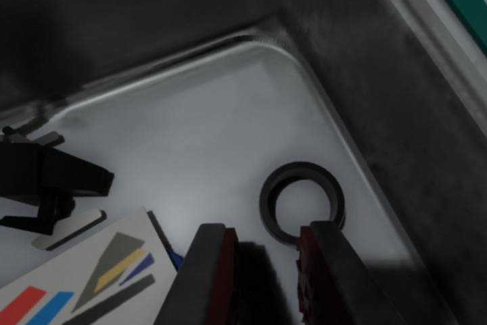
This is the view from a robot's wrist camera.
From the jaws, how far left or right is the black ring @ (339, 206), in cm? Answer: right 1.9 cm
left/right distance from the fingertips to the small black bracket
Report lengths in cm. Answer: left 6.2 cm
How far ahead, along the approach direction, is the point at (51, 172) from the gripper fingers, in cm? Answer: 2.1 cm
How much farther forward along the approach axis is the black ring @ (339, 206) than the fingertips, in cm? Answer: 1.6 cm
